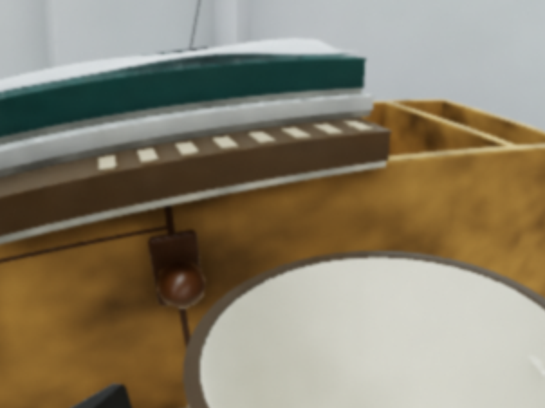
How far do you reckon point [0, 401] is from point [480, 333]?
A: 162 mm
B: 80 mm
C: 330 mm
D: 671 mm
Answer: A
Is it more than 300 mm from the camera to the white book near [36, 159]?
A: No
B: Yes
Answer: A
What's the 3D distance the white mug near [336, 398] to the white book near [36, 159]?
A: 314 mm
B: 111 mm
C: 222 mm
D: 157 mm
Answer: B
